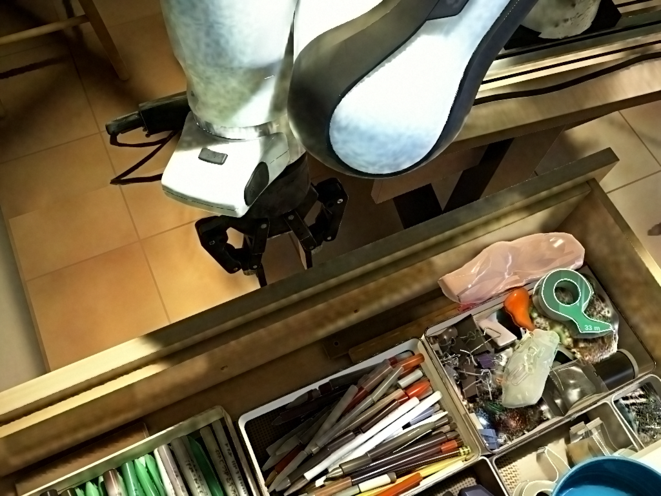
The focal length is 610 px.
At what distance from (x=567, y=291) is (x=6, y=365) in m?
1.008

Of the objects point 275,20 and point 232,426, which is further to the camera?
point 232,426

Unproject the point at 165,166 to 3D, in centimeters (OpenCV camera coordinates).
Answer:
(-44.7, -22.1, 164.8)

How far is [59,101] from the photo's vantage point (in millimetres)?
1711

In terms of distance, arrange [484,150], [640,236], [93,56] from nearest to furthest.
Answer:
[484,150]
[640,236]
[93,56]

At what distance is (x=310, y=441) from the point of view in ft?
2.148

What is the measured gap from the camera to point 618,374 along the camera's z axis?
681mm

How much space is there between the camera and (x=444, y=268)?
2.294ft

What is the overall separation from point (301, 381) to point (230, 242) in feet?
2.976

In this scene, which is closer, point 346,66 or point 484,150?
point 346,66

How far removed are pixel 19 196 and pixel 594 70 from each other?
1.390 meters

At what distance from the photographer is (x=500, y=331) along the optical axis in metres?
0.720

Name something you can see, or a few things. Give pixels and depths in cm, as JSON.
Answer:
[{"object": "pen", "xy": [341, 484], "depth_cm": 62.1}, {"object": "black cylinder", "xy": [627, 365], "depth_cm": 68.6}, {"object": "wooden chair", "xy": [90, 16], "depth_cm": 154.3}, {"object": "translucent pink bag", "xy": [498, 270], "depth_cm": 69.2}]

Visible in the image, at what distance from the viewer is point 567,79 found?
856mm

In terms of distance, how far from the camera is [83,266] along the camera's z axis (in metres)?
1.512

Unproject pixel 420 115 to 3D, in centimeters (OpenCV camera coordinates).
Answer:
(4.7, -6.8, 31.5)

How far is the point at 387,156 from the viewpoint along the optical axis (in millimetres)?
331

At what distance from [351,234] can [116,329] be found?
62.8 centimetres
